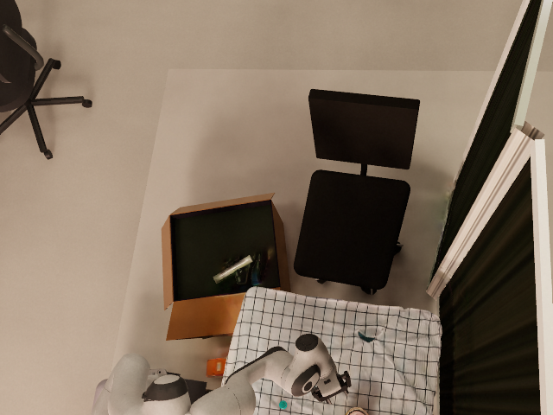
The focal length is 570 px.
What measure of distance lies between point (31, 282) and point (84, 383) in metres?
0.626

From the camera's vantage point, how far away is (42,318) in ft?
9.721

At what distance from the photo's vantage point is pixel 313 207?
8.004 feet

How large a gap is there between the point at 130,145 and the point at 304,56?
1090 mm

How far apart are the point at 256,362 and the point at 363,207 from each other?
0.931 meters

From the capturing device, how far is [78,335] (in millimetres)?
2901

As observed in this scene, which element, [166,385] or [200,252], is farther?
[200,252]

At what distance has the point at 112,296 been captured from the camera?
293.9 cm

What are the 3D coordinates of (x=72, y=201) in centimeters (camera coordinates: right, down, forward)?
(-112.3, -3.6, 315.8)

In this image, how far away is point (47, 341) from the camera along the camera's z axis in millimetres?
2918

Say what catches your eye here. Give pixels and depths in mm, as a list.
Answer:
- office chair (359,251): 2347 mm

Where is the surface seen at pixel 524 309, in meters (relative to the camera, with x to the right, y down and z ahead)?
(0.469, 0.194, 1.089)

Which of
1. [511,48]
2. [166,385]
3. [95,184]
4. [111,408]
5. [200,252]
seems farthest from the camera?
[95,184]

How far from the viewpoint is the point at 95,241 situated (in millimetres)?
3055

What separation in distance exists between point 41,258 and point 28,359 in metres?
0.520

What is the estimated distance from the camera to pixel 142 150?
3188 mm

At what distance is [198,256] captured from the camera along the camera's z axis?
2603 mm

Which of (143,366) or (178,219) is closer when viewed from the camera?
(143,366)
